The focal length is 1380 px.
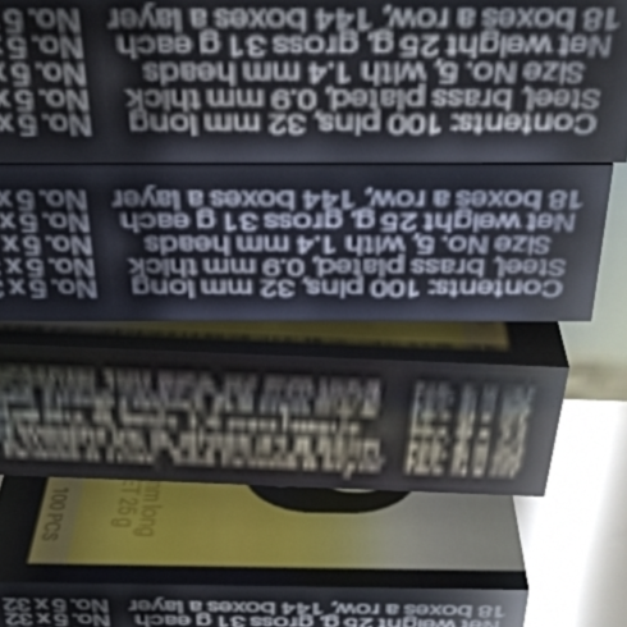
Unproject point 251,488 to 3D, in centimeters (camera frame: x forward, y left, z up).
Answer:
(17.7, 0.8, -2.3)

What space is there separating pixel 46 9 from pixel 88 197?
19 millimetres

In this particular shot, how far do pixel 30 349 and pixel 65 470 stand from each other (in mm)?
16

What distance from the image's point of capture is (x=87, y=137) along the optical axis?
13.0cm

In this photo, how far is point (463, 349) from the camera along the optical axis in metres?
0.145

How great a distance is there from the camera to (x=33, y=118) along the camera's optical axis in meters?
0.129

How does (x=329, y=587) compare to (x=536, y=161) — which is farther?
(x=329, y=587)

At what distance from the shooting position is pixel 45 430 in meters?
0.147

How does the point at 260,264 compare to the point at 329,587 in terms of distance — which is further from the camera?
the point at 329,587

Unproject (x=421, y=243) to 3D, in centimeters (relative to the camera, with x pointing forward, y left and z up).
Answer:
(13.6, -1.1, 0.7)

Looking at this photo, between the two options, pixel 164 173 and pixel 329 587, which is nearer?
pixel 164 173

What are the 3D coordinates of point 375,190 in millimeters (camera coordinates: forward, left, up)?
(133, -6, 12)

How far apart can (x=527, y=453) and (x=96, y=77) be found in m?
0.060

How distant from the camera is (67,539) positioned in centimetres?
16.8

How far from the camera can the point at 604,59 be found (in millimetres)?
126

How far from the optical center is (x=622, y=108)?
0.422ft

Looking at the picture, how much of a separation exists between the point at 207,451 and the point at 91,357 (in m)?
0.017

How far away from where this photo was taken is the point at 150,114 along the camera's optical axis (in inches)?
5.09

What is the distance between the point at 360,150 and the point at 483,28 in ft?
0.052

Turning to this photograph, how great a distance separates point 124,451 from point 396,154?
0.045 metres

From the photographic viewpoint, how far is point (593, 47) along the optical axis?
0.412 ft
